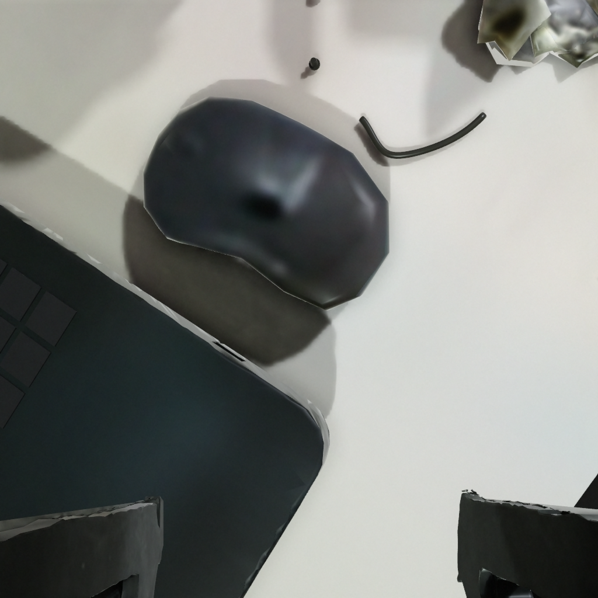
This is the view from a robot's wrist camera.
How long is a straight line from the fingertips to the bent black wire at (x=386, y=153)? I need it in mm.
160
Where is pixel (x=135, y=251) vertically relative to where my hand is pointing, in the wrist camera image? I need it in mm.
52 up
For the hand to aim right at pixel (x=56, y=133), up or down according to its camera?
up
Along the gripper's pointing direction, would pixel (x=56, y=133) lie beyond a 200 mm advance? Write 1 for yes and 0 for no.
0
